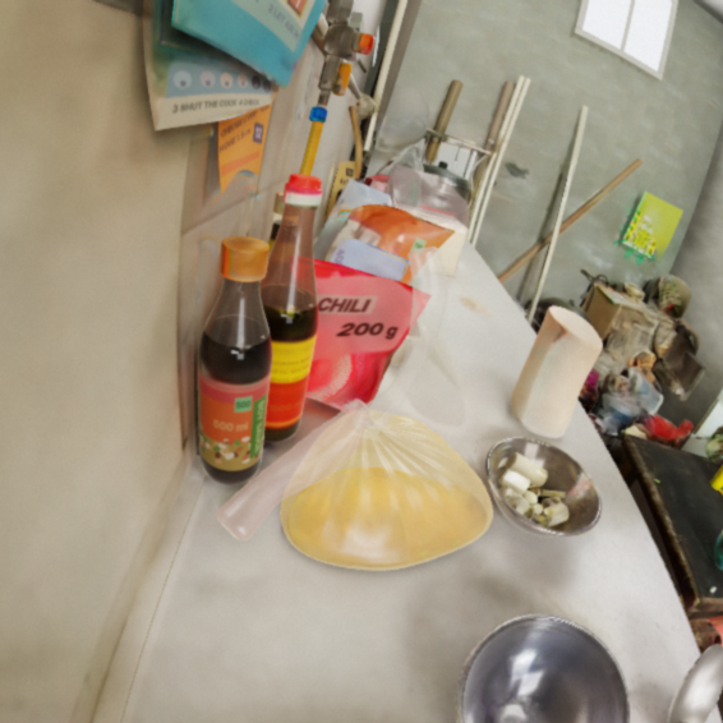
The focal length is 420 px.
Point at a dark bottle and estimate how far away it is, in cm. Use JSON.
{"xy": [224, 434], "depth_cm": 34.7}
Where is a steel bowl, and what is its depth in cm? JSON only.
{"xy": [574, 483], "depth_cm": 45.1}
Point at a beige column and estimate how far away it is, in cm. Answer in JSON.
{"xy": [560, 367], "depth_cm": 53.4}
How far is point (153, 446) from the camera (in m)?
0.280
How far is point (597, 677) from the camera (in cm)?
22.9
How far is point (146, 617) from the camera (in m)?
0.251
